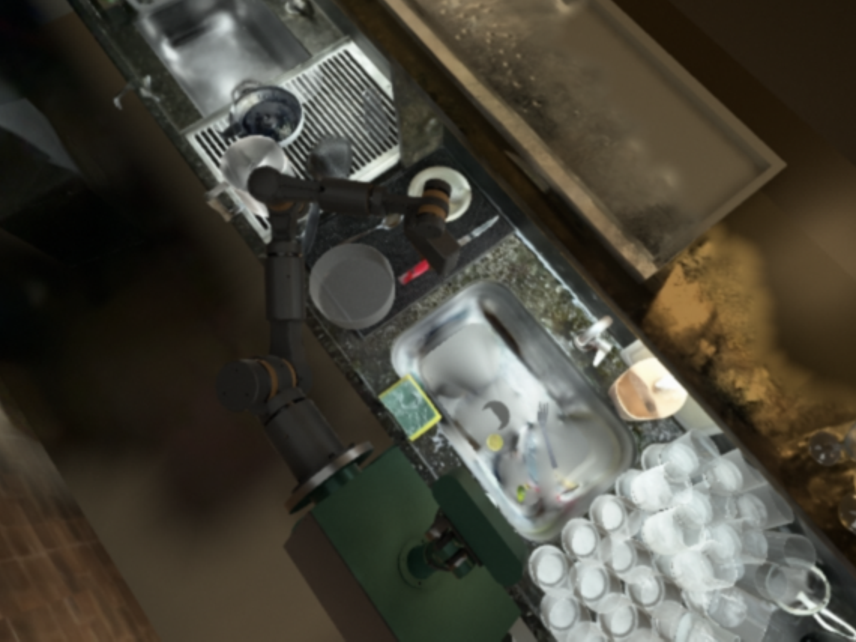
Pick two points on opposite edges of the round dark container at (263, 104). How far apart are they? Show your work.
Actual size ≈ 18.3 cm
Edge pixels: (229, 110), (303, 119)
Size in the image = sqrt((303 - 229)^2 + (119 - 110)^2) = 75 px
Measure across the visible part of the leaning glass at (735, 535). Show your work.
Actual size ≈ 8.0 cm
Edge pixels: (735, 518), (735, 563)
Size in the image = 563 - 518 = 45 px
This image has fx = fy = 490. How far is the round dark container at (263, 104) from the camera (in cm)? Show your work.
Depth = focal length * actual size / size in the image = 490 * 18.3 / 75 = 119.6 cm
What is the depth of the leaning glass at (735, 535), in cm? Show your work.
Depth = focal length * actual size / size in the image = 490 * 8.0 / 45 = 87.1 cm
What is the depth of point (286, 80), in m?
1.33
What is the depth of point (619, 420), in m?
1.16
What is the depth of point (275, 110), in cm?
130.2
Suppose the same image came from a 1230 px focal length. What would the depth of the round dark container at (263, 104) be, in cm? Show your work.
Depth = focal length * actual size / size in the image = 1230 * 18.3 / 75 = 300.1 cm
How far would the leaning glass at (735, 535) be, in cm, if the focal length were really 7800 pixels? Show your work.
Depth = focal length * actual size / size in the image = 7800 * 8.0 / 45 = 1386.7 cm
